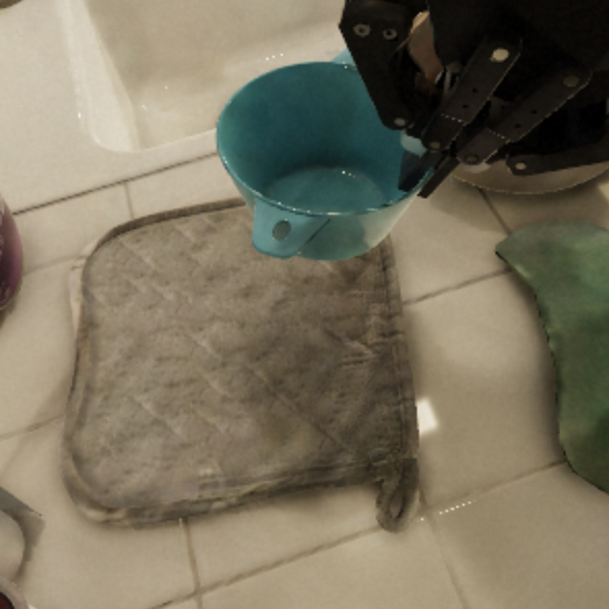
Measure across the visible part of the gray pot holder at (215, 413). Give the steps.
Actual size ≈ 18.9 cm
Opposite edges: (76, 358), (410, 368)
Size in pixels = sqrt((410 - 76)^2 + (368 - 358)^2) = 334 px
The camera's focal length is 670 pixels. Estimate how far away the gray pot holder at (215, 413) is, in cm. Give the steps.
Depth = focal length * actual size / size in pixels = 670 * 18.9 / 334 = 37.9 cm
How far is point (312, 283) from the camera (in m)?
0.39
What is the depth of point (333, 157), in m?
0.35
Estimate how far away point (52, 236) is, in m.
0.45
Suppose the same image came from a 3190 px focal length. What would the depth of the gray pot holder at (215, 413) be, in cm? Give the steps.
Depth = focal length * actual size / size in pixels = 3190 * 18.9 / 334 = 180.5 cm
